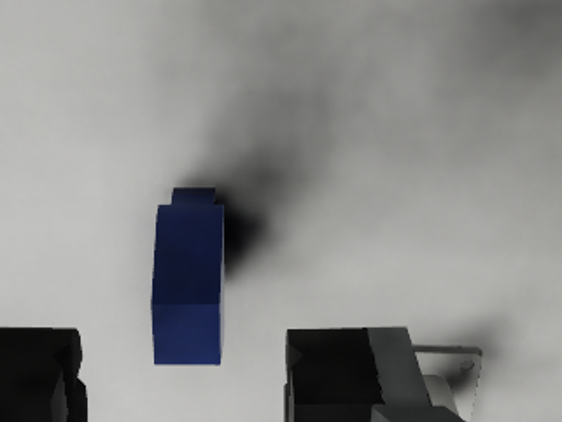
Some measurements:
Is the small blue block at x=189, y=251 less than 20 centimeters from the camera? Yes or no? yes
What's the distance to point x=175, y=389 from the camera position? 15.3 centimeters
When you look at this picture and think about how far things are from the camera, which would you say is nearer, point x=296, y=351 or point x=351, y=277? point x=296, y=351
